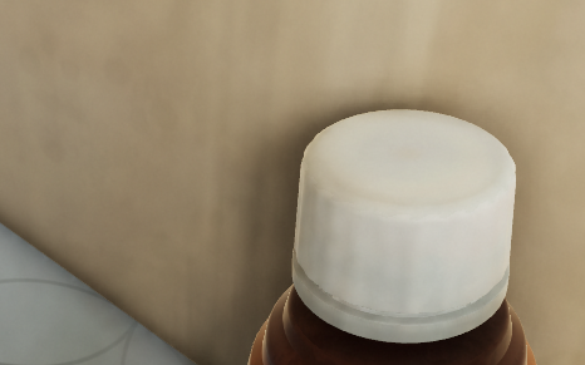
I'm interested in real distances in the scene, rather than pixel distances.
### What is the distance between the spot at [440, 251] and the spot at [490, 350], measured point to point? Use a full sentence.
The vector from the spot at [440, 251] to the spot at [490, 350] has a length of 21 mm.

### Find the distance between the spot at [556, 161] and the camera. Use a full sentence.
The spot at [556, 161] appears at a camera distance of 154 mm.

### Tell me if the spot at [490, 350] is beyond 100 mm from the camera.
Yep

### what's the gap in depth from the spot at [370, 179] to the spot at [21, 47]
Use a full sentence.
Subtracting the depth of the spot at [370, 179] from that of the spot at [21, 47] gives 40 mm.

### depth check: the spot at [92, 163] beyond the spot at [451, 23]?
Yep

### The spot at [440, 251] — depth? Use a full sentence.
Seen from the camera, the spot at [440, 251] lies at a depth of 128 mm.

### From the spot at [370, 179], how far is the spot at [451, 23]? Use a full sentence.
Going straight from the spot at [370, 179] to the spot at [451, 23] covers 30 mm.

